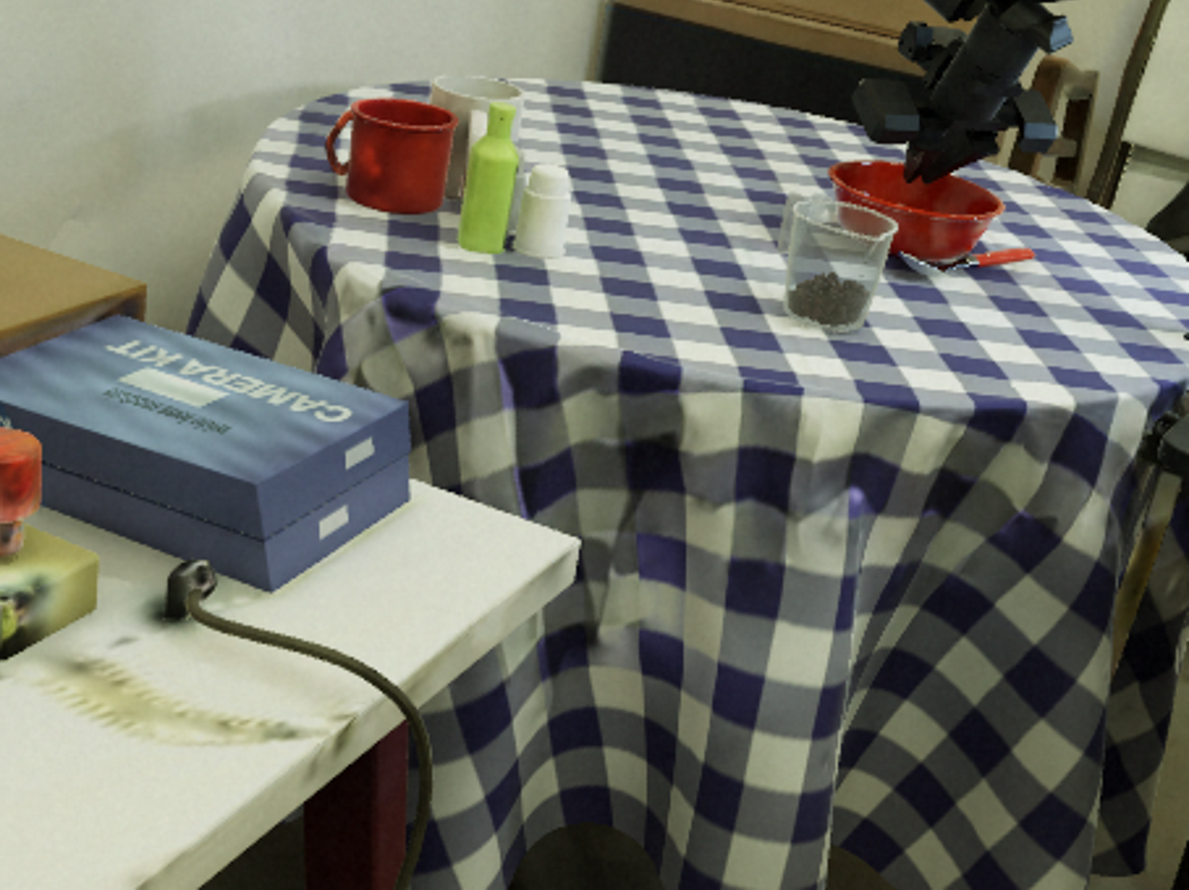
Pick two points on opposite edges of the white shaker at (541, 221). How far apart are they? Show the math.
Physical size ~ 7.7 cm
Edge pixels: (538, 258), (548, 165)
Size in pixels = sqrt((548 - 538)**2 + (258 - 165)**2) = 94 px
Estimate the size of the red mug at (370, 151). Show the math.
Physical size ~ 10.7 cm
Edge pixels: (325, 143), (447, 165)
Size in pixels = sqrt((447 - 325)**2 + (165 - 143)**2) = 124 px
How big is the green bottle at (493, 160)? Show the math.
Physical size ~ 12.4 cm
Edge pixels: (479, 253), (502, 102)
Size in pixels = sqrt((502 - 479)**2 + (253 - 102)**2) = 153 px
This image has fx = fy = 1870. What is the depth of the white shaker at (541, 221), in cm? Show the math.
Distance from the camera = focal length * physical size / size in pixels = 1870 * 7.7 / 94 = 153.2 cm
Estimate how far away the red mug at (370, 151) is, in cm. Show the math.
Distance from the camera = focal length * physical size / size in pixels = 1870 * 10.7 / 124 = 161.4 cm
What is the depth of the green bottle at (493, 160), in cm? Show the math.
Distance from the camera = focal length * physical size / size in pixels = 1870 * 12.4 / 153 = 151.6 cm
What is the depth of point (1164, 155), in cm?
274.2
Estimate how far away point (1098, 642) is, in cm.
146.0
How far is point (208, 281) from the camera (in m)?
1.652
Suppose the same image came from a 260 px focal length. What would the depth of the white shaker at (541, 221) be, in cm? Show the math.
Distance from the camera = focal length * physical size / size in pixels = 260 * 7.7 / 94 = 21.3 cm
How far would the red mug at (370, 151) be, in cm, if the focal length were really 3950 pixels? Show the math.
Distance from the camera = focal length * physical size / size in pixels = 3950 * 10.7 / 124 = 340.8 cm
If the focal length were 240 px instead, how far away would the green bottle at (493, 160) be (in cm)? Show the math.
Distance from the camera = focal length * physical size / size in pixels = 240 * 12.4 / 153 = 19.5 cm
